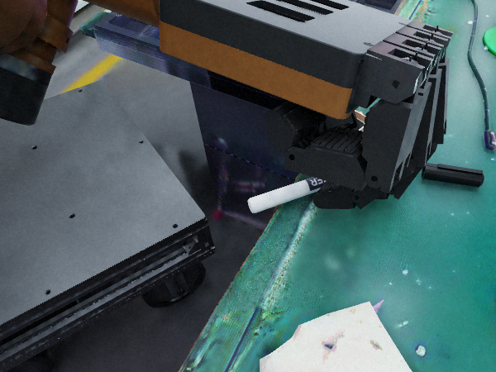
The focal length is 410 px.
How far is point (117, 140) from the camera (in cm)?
91.7
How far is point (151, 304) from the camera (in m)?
1.039
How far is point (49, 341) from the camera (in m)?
0.769
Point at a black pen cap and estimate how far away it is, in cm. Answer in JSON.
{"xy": [440, 176], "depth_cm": 35.4}
